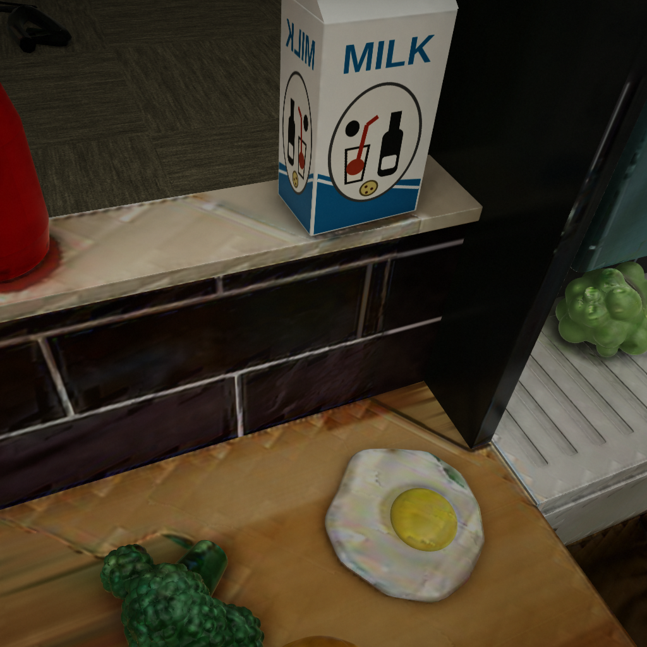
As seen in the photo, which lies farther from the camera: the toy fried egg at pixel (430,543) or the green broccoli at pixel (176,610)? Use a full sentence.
Of the toy fried egg at pixel (430,543) and the green broccoli at pixel (176,610), the one sitting further away is the toy fried egg.
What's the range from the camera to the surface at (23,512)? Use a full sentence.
Looking through the camera, the surface at (23,512) is about 0.262 m away.
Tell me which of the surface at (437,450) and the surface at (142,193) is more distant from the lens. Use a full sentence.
Seen from the camera, of the surface at (437,450) and the surface at (142,193) the further one is the surface at (142,193).
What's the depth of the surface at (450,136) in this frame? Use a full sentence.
The distance from the camera to the surface at (450,136) is 0.254 m.
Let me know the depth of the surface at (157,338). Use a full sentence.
The picture puts the surface at (157,338) at a depth of 0.231 m.
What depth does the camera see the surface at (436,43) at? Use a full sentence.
The distance from the camera to the surface at (436,43) is 0.191 m.
